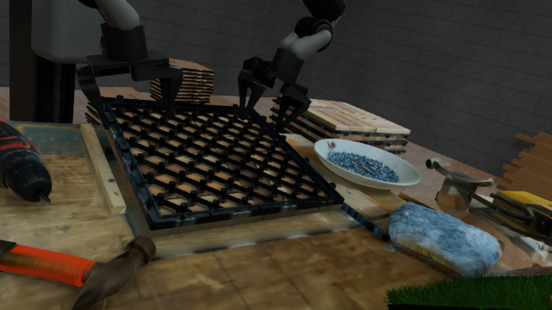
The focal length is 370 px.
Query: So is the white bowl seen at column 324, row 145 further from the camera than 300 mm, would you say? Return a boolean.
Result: True
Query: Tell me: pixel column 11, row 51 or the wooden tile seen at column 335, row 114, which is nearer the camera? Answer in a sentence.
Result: That's pixel column 11, row 51.
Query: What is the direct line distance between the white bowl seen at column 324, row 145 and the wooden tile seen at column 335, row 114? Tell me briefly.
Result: approx 285 mm
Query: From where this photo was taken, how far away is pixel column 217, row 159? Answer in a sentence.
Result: The depth is 594 mm.
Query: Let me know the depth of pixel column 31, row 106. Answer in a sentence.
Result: I'd say 870 mm.
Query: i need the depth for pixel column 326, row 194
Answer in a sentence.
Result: The camera is 615 mm from pixel column 326, row 194.
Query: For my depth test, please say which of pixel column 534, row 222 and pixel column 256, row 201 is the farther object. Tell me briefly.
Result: Pixel column 534, row 222, by depth.
